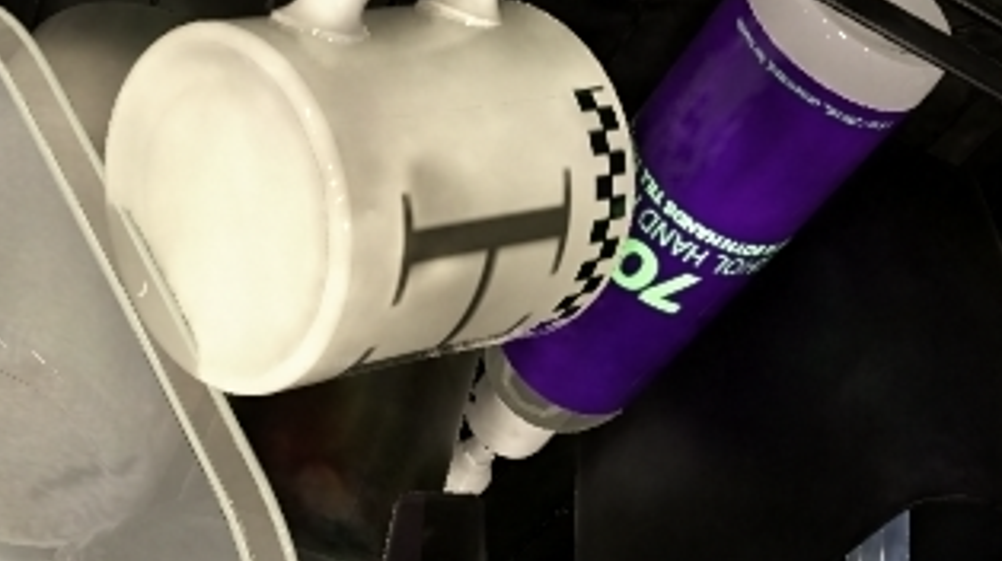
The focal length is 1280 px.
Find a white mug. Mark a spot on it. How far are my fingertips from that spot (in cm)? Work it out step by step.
Where the fingertips would meet: at (441, 555), depth ≈ 15.6 cm
White mug: at (311, 145), depth ≈ 22.6 cm
Forward = object depth − fingertip depth = 22.6 − 15.6 = 7.0 cm
Right of the fingertips ≈ -2.8 cm
Down from the fingertips ≈ -5.7 cm
Straight-line distance = √(forward² + right² + down²) = √(7.0² + (-2.8)² + (-5.7)²) = 9.5 cm
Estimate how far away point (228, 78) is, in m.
0.242
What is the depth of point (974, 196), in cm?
31.7
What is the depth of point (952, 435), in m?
0.249
